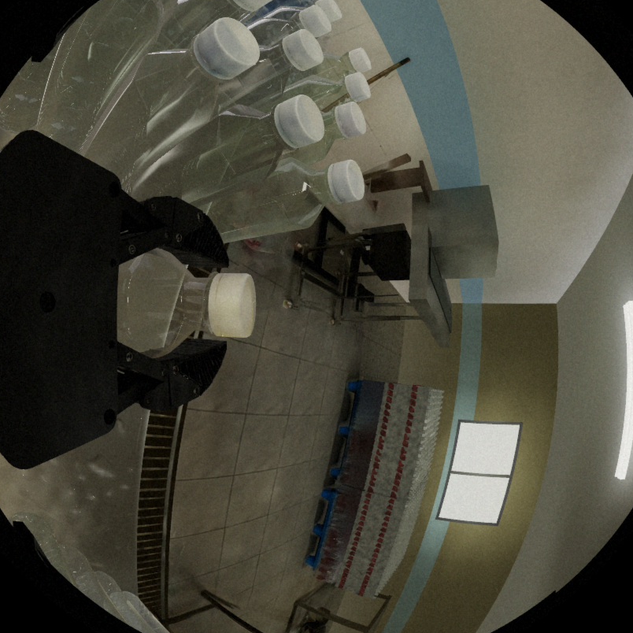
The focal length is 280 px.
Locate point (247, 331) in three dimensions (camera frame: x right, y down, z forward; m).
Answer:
(-0.030, 0.007, 0.123)

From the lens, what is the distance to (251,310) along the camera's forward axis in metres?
0.130

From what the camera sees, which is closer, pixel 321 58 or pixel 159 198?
pixel 159 198

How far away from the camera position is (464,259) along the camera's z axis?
1552 mm

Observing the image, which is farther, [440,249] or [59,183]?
[440,249]

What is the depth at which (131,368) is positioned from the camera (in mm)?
94

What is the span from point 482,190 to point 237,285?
1.814 metres

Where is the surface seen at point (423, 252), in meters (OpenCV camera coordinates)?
(0.569, -0.327, 1.384)

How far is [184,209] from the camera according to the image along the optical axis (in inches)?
4.91

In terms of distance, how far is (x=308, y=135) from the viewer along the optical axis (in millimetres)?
125

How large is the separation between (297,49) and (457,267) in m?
1.821

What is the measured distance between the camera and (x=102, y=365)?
2.56 inches

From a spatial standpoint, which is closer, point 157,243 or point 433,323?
point 157,243

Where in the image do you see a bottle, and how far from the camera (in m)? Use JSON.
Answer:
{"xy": [156, 91], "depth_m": 0.086}

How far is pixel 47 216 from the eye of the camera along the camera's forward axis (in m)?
0.042

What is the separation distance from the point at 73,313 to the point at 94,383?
0.069 ft

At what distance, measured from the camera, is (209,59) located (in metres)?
0.075
